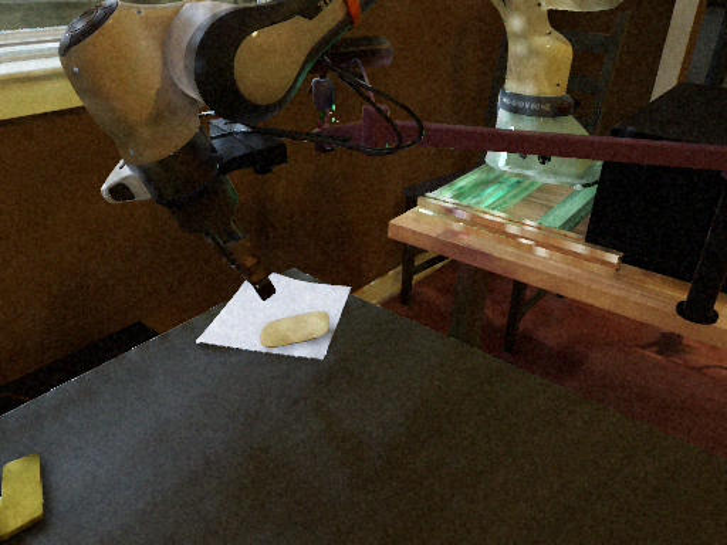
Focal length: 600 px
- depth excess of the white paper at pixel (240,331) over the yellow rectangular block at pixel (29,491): 24.4 centimeters.
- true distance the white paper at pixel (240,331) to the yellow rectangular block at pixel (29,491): 31.1 centimeters.
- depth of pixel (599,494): 58.5 centimeters.
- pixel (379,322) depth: 83.5 centimeters.
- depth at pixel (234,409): 67.5 centimeters.
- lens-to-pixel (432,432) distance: 65.3 centimeters.
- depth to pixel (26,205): 116.4 centimeters.
